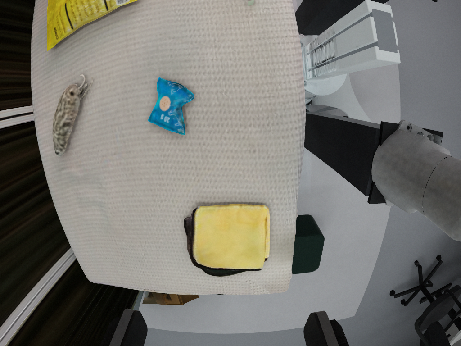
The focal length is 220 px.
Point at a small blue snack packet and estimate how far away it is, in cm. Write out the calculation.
Pixel: (166, 111)
Endpoints: (165, 129), (177, 82)
Size in pixels = sqrt((177 - 165)^2 + (129 - 82)^2) = 49 px
Actual size: about 8.1 cm
Depth = focal length * actual size / size in pixels = 220 * 8.1 / 49 = 36.4 cm
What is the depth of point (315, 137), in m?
0.706
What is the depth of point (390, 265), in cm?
131.1
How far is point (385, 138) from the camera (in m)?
0.341
